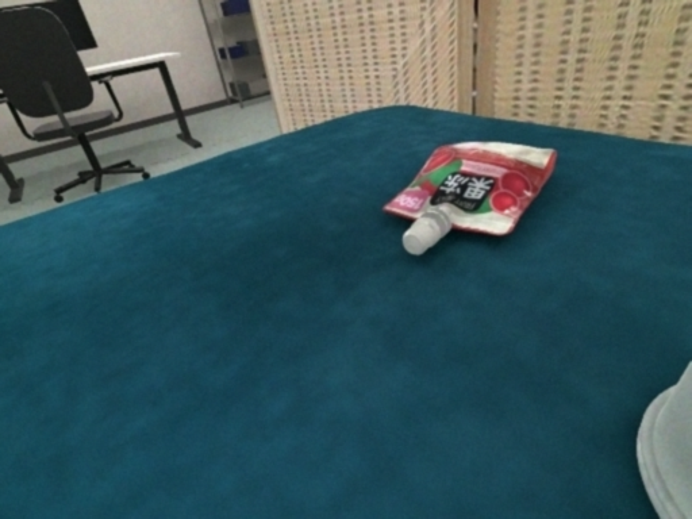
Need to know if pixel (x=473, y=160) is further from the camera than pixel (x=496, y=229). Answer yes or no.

yes

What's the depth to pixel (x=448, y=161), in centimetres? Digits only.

28

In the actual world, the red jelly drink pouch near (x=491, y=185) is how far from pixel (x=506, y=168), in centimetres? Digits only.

2

